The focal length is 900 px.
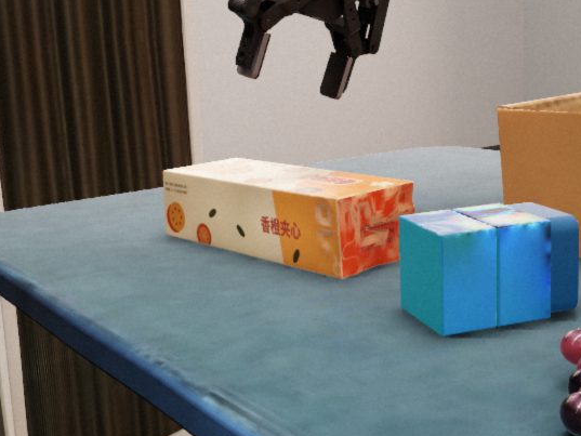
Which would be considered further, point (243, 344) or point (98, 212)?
point (98, 212)

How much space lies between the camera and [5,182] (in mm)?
1555

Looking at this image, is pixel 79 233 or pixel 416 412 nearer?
pixel 416 412

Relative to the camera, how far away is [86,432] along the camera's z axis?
5.721 ft

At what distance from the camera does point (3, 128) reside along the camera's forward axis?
1541 mm

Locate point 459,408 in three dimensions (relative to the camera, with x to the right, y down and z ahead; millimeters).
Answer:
(81, 91, 435)

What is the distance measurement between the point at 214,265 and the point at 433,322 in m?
0.227

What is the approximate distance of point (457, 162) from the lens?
113.7cm

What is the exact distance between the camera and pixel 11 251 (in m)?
0.791

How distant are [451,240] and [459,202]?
388 millimetres

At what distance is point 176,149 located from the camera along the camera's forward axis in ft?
6.041

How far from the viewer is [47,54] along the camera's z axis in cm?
158.9

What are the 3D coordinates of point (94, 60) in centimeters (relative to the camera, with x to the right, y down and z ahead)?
(-36.2, -29.2, 166.6)

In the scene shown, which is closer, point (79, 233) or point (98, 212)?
point (79, 233)

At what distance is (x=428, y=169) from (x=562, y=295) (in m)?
0.559

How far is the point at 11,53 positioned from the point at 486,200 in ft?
3.149

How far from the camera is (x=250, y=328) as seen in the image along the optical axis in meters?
0.562
